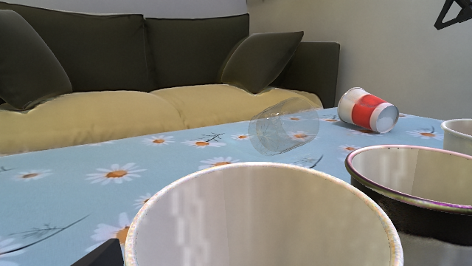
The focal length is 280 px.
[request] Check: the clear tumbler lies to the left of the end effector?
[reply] no
